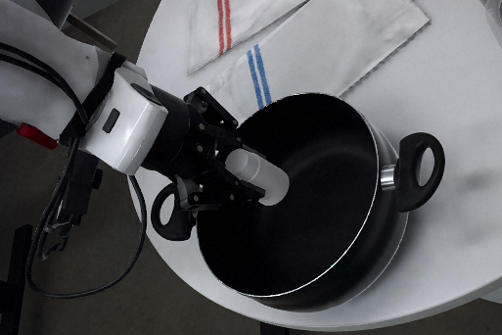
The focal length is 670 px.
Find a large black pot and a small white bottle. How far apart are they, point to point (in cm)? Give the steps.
Large black pot: pixel (357, 209), depth: about 80.2 cm
Small white bottle: pixel (269, 178), depth: about 71.2 cm
Difference across the image: about 10.5 cm
Depth difference = 80.2 - 71.2 = 9.0 cm
Distance = sqrt(difference across the image^2 + depth difference^2) = sqrt(10.5^2 + 9.0^2) = 13.8 cm
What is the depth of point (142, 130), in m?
0.536
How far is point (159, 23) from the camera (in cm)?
120.5
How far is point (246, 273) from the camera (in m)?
0.822
